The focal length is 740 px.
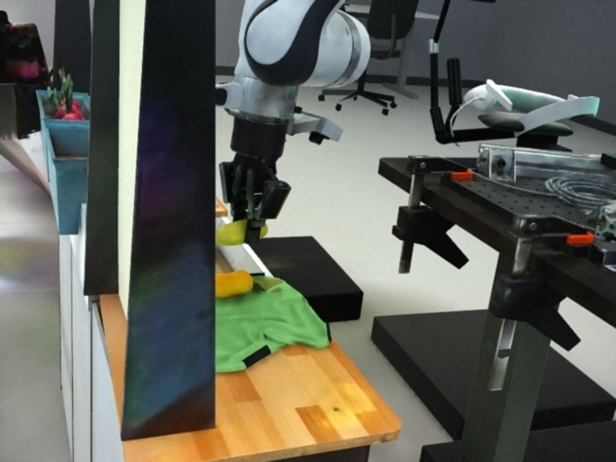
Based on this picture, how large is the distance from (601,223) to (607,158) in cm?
24.8

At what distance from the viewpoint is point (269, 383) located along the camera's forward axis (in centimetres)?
85.0

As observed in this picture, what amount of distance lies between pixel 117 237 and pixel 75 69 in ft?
2.27

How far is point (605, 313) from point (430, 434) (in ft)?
3.61

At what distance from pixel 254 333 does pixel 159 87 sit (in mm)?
427

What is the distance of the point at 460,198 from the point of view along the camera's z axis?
3.440 ft

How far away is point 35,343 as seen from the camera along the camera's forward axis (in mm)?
1990

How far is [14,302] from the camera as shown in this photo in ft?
7.21

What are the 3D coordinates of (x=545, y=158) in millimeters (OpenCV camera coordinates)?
(367, -112, 1136)

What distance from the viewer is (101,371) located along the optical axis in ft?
3.09

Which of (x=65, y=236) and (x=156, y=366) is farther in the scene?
(x=65, y=236)

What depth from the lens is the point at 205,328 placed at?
28.10 inches

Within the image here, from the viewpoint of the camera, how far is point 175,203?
25.90 inches

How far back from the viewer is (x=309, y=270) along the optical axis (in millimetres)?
2390

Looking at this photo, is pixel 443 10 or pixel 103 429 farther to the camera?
pixel 443 10

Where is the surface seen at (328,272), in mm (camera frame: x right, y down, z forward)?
(67, 134, 2394)

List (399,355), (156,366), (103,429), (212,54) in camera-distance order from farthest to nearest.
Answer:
(399,355) → (103,429) → (156,366) → (212,54)
